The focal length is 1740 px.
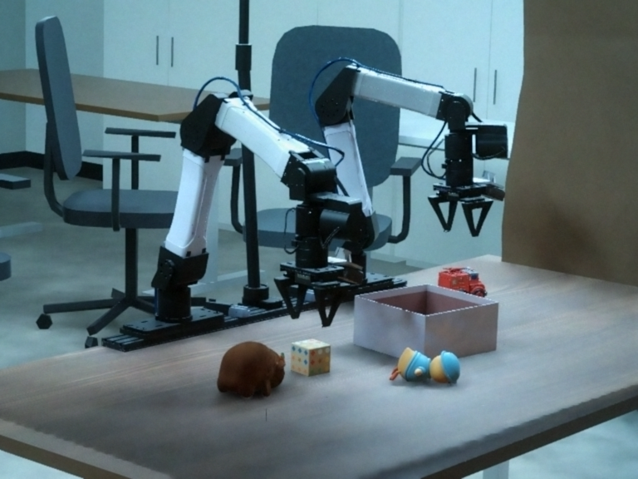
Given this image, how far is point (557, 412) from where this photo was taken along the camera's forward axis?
2821 mm

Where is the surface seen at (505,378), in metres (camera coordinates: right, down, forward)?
(0.322, 0.241, 3.015)

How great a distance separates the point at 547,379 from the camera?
3.02m

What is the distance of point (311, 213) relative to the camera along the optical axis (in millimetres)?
2948

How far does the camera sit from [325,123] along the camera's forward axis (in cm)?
351.9

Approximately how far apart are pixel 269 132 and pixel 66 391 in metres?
0.56

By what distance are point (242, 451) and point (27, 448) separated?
0.32 meters

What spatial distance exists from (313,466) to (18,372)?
68.0 centimetres

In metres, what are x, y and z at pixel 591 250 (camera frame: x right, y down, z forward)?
(0.601, 0.025, 3.841)

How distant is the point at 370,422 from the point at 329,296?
0.79 meters

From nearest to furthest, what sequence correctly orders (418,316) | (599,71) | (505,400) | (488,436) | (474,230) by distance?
1. (488,436)
2. (505,400)
3. (418,316)
4. (474,230)
5. (599,71)

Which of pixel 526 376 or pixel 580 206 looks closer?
pixel 526 376

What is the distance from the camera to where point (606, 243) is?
3.81m

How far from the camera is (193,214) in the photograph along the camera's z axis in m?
3.13

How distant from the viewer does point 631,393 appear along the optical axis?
2944 mm

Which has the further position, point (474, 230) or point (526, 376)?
point (474, 230)

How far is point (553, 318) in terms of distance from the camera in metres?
3.46

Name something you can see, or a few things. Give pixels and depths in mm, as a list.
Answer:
- brown animal toy (267, 366): 2865 mm
- patterned cube (312, 363): 2989 mm
